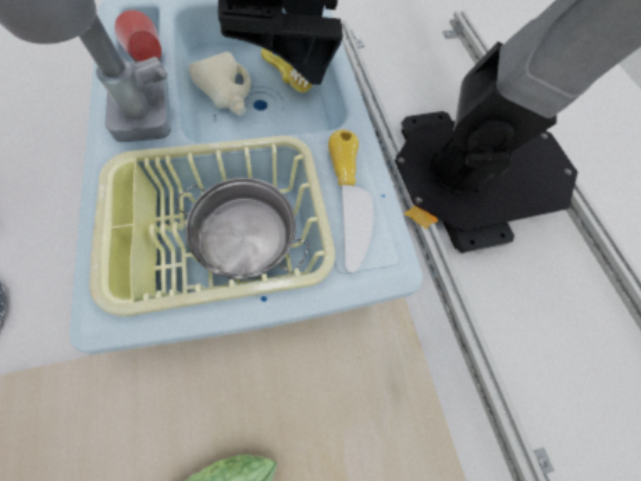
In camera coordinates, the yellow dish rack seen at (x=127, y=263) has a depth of 24.9 cm.
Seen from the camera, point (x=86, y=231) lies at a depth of 23.2 cm.
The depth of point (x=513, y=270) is 38.9 cm.
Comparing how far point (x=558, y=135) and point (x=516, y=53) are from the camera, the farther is point (x=558, y=135).
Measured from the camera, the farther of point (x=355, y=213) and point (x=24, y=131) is point (x=24, y=131).
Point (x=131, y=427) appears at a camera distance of 26.4 cm.
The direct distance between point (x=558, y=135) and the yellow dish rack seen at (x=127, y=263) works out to 58.5 cm.
